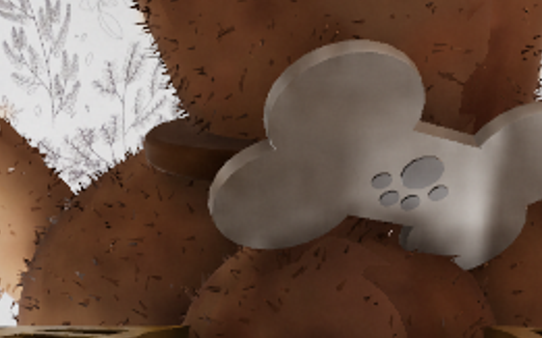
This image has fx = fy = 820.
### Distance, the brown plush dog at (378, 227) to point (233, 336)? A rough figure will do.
Around 0.03 metres.

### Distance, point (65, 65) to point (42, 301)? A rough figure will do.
Around 0.28 metres.

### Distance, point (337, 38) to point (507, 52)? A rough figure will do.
Around 0.03 metres.

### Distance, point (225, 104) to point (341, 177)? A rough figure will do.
Around 0.05 metres.

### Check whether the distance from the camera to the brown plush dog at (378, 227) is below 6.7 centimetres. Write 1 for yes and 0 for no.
0

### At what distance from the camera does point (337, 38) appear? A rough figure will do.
0.14 metres or so.

